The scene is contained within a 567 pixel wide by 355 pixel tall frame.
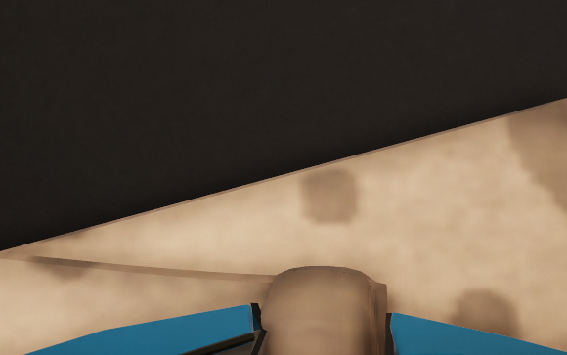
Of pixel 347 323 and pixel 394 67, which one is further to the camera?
pixel 394 67

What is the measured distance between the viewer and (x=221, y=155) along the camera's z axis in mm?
125

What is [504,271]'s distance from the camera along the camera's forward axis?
0.110 m

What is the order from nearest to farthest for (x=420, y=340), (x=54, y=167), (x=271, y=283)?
(x=420, y=340) → (x=271, y=283) → (x=54, y=167)

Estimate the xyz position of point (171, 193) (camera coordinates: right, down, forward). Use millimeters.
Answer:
(-16, 2, 123)

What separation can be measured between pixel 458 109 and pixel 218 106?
35mm

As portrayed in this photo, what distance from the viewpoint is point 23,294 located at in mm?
106

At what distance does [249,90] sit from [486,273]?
0.044 m

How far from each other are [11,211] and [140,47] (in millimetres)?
31

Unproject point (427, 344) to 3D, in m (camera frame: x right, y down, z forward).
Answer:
(0.014, 0.016, 0.083)

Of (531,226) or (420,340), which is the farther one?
(531,226)

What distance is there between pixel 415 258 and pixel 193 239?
0.029m

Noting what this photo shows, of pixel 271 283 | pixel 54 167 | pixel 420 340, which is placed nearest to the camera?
pixel 420 340

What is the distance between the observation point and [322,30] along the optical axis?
0.433 ft

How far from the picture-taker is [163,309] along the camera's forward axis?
0.343ft

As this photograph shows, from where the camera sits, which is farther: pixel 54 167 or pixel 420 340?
pixel 54 167

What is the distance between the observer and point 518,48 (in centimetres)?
12.8

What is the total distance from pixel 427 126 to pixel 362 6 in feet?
0.074

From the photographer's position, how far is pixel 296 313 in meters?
0.088

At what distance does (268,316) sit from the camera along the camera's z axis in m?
0.090

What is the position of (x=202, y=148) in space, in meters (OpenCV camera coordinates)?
(-0.012, -0.004, 0.126)

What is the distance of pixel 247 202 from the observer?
0.116 m
